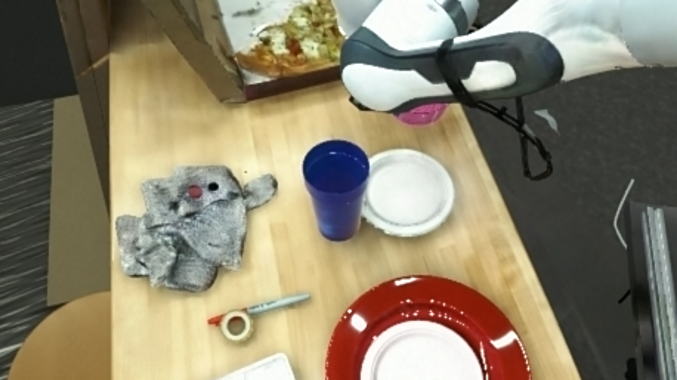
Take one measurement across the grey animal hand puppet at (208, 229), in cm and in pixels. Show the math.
Real size ≈ 16.2 cm
Edge pixels: (144, 200), (243, 245)
Size in pixels = √((243 − 144)² + (245 − 200)²) = 109 px
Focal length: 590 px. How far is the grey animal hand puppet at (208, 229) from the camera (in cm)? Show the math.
Depth = focal length × real size ÷ size in pixels = 590 × 16.2 ÷ 109 = 87.7 cm
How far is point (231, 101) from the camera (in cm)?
101.9
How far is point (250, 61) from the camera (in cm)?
106.6
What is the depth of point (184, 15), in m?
0.829
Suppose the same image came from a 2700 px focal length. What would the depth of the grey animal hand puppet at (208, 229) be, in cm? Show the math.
Depth = focal length × real size ÷ size in pixels = 2700 × 16.2 ÷ 109 = 401.3 cm
